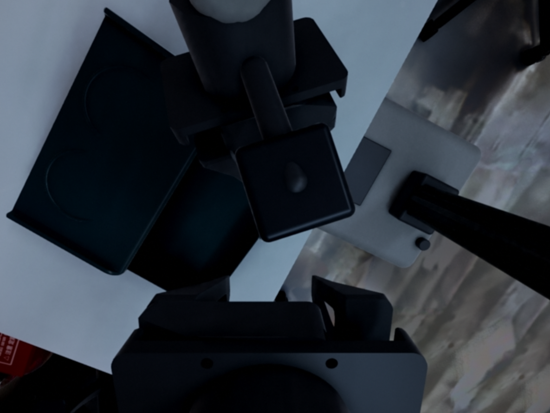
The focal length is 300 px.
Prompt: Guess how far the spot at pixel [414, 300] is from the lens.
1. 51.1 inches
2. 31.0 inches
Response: 1

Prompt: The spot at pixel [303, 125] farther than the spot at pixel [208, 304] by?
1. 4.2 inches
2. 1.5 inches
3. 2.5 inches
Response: 3

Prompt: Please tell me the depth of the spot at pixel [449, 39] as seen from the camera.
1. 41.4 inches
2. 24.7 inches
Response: 1

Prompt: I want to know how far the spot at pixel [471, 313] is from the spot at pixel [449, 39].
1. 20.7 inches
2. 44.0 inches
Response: 2

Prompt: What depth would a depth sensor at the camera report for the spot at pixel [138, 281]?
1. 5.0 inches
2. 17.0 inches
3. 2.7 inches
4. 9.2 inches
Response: 2

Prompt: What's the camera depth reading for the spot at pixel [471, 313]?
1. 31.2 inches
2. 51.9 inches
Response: 2

